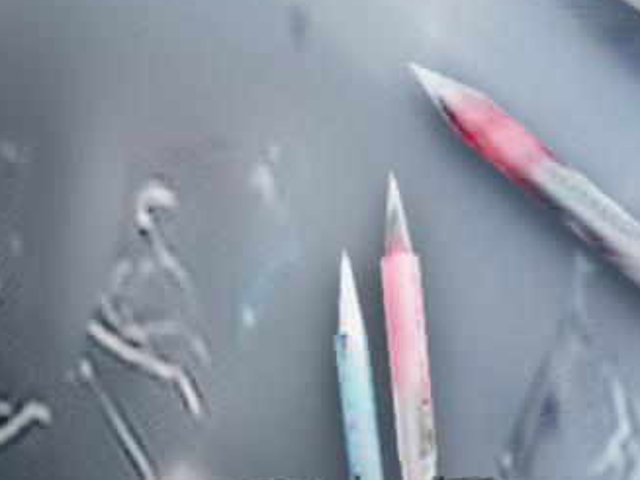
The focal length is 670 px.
From where the picture was taken, the spot at pixel x=408, y=314 is about 14.5 cm away.
A string stretched from the spot at pixel x=466, y=98 to the spot at pixel x=415, y=322 would measure 5.0 cm.
A straight line from the spot at pixel x=408, y=314 to the spot at pixel x=472, y=130 would be 4.2 cm long.
The actual distance between the spot at pixel x=404, y=332 and the spot at pixel x=357, y=345 is close to 1.1 cm.
By my estimate, the spot at pixel x=390, y=185 is 15.5 cm from the camera.
The spot at pixel x=404, y=332 is at a depth of 14.5 cm.
